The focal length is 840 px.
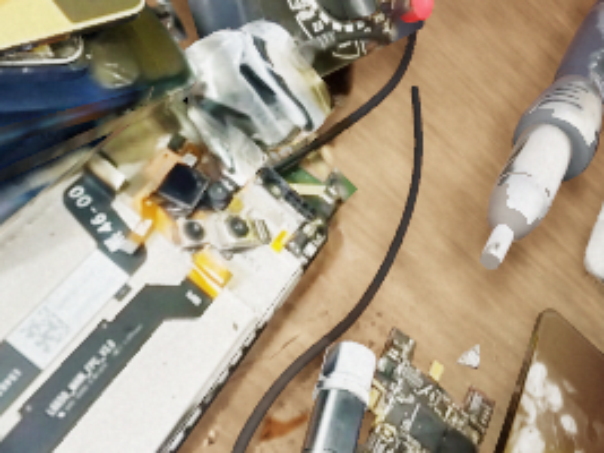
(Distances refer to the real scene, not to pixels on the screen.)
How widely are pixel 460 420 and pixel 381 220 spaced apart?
0.077 meters

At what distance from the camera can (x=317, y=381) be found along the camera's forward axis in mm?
258

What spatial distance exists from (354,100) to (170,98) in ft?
0.349

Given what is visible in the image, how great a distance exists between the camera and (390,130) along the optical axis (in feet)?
1.094

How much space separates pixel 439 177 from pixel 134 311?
0.153 meters

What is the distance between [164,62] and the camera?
9.61 inches

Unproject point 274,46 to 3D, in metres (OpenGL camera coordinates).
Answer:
(-0.008, 0.057, -0.269)

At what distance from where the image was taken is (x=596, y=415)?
31.2 centimetres

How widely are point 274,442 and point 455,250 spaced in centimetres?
11.8

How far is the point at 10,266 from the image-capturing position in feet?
0.714

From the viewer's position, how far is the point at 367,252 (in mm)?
295

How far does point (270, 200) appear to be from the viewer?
274mm

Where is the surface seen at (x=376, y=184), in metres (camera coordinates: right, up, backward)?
(0.028, 0.016, -0.314)

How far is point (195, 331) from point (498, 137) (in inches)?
7.58

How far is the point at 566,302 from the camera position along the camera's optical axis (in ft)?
1.120

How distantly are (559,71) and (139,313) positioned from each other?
0.256 meters

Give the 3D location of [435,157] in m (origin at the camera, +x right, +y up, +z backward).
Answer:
(0.055, 0.028, -0.341)

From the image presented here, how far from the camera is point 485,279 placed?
0.321m
